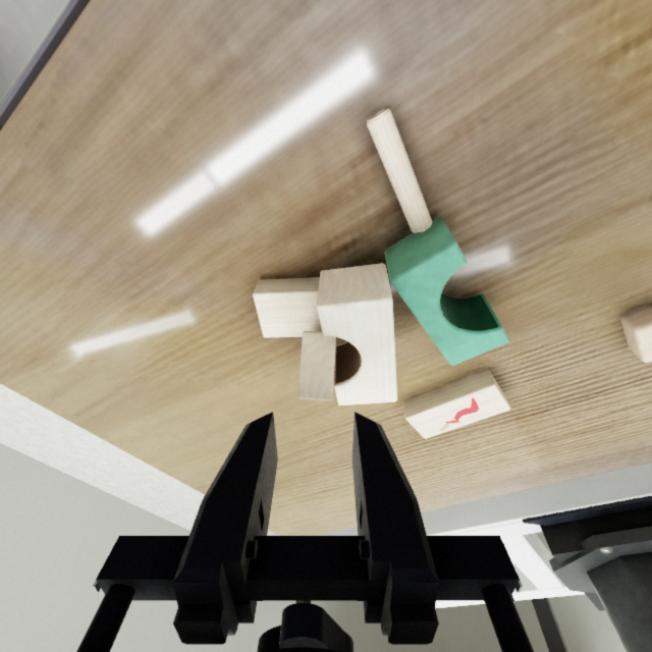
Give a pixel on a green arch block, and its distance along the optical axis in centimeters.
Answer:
[427,264], 12.6 centimeters

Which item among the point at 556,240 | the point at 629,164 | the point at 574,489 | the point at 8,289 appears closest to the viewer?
the point at 629,164

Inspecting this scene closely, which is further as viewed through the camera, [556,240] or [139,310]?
[139,310]

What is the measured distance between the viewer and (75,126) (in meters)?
0.129

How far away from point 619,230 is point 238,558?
188 millimetres

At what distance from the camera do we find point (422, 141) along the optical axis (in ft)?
0.414

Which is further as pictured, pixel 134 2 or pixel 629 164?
pixel 629 164

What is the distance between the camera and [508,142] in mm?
125

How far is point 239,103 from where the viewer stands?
0.399 ft

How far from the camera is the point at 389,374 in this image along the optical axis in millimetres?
145

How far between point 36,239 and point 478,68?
0.203 m

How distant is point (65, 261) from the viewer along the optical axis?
0.167 metres

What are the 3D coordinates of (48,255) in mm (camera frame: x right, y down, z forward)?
(-138, -35, 165)

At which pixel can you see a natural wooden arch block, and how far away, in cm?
(367, 357), 13.9 cm

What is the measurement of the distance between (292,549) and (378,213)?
0.126m

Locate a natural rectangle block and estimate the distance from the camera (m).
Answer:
(318,389), 0.132 m

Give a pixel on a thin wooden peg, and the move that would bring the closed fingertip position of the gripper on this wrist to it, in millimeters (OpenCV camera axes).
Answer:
[419,223], offset (43, -83, 13)

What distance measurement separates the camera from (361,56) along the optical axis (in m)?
0.112

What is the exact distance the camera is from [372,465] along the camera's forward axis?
96mm

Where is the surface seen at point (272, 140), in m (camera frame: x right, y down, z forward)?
(-0.021, -0.072, 0.128)

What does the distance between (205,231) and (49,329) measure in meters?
0.125
